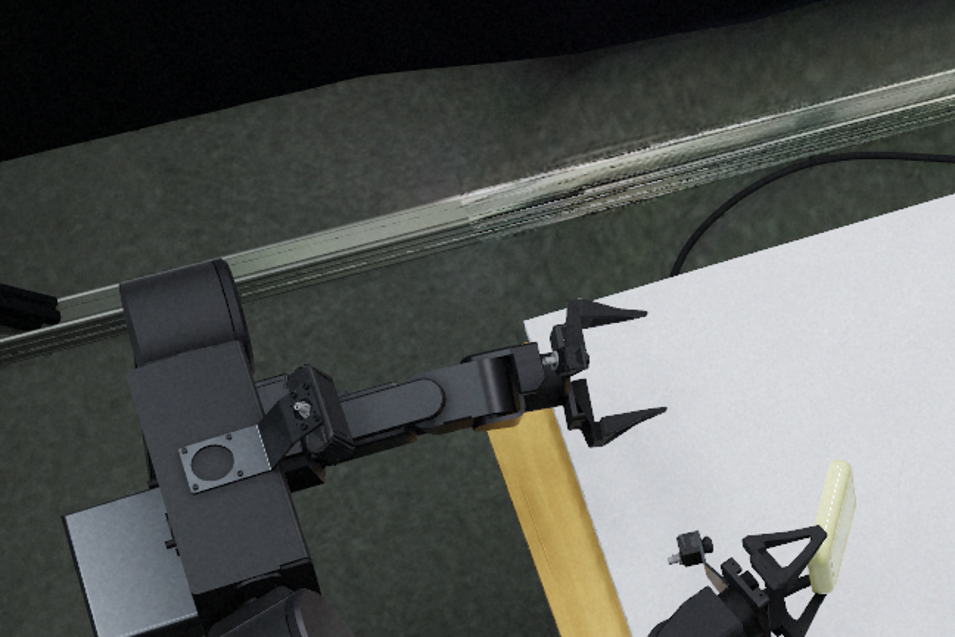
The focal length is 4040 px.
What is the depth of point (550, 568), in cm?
425.2
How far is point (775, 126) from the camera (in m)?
5.309
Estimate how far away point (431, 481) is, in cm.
508.2
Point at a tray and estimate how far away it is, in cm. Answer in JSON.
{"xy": [843, 503], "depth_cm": 395.0}
